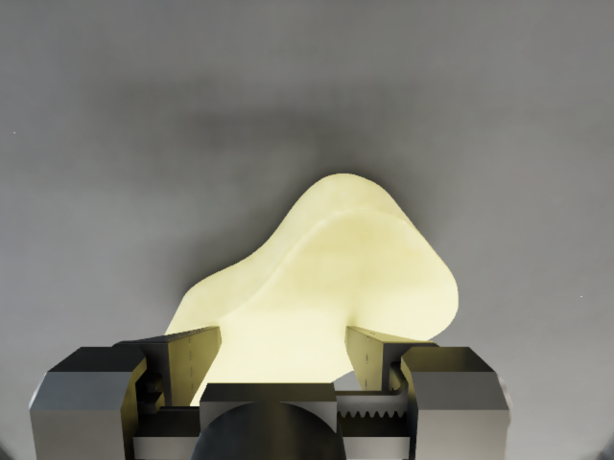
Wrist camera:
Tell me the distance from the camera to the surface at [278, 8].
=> 6.7 inches.
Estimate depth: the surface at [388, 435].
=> 4.6 inches.
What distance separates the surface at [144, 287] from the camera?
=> 10.3 inches.
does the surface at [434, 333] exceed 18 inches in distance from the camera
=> No.
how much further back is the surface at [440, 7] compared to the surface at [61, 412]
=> 2.7 inches.
